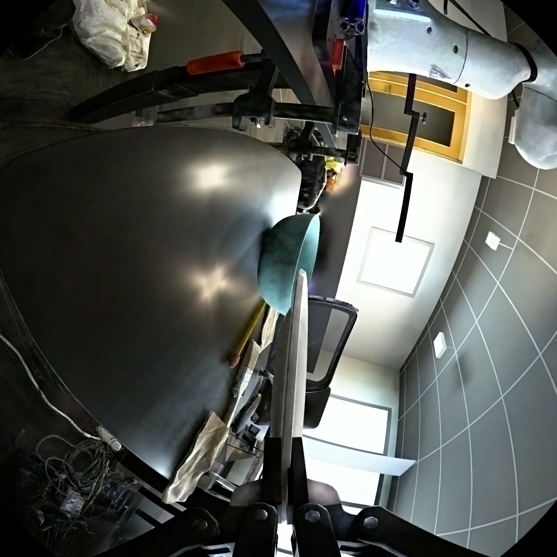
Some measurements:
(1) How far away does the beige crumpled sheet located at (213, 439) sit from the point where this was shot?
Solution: around 32.2 centimeters
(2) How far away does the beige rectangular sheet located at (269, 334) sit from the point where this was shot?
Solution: around 54.3 centimeters
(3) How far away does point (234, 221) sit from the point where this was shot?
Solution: around 26.5 centimeters
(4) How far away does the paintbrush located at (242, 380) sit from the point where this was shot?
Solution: around 39.9 centimeters
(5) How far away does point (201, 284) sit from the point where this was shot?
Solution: around 23.3 centimeters
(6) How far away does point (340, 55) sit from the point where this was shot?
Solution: around 15.8 centimeters
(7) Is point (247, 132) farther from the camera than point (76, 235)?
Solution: yes
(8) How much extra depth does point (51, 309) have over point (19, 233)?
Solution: around 2.4 centimeters
